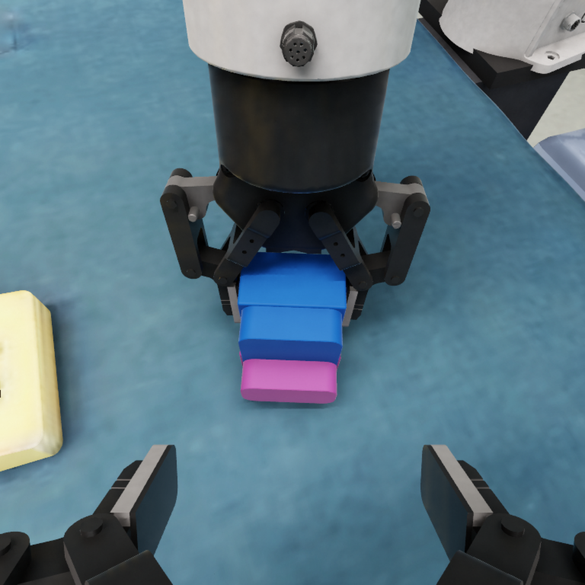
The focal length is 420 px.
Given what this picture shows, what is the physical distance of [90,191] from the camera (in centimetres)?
38.0

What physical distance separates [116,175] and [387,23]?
0.32m

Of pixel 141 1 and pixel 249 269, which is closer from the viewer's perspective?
pixel 249 269

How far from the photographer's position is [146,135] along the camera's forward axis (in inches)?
16.45

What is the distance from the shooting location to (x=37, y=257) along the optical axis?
344 millimetres

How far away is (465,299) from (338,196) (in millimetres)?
176

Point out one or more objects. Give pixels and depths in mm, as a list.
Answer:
- pink toy block (256, 378): 251 mm
- blue toy block (300, 308): 240 mm

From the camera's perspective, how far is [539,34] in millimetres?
441

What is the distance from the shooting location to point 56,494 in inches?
10.15

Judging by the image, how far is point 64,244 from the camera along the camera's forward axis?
35.1 centimetres

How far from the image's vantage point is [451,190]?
39.0 centimetres

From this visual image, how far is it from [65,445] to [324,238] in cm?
21.4

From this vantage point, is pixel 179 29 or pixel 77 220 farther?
pixel 179 29

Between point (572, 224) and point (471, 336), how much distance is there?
157 mm

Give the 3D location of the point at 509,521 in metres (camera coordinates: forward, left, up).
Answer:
(0.101, -0.052, -0.055)

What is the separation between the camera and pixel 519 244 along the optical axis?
360mm

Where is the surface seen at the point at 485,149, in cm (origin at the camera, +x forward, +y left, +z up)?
(41.8, -19.2, 14.2)

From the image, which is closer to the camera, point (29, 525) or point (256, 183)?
point (256, 183)
